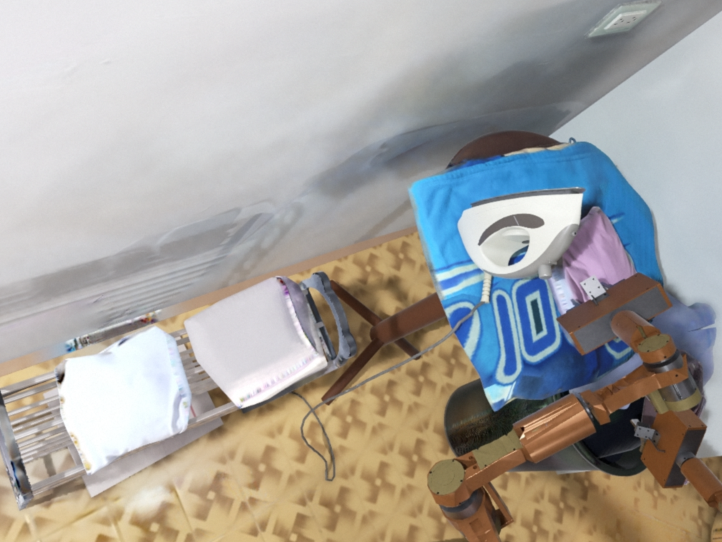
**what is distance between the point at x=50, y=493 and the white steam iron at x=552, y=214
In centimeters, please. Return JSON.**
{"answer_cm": 130.0}

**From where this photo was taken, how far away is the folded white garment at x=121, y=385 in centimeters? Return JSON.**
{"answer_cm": 96.1}

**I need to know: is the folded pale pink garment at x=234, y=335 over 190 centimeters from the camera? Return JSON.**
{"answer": false}

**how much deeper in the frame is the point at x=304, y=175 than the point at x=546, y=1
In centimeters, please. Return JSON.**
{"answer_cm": 26.3}

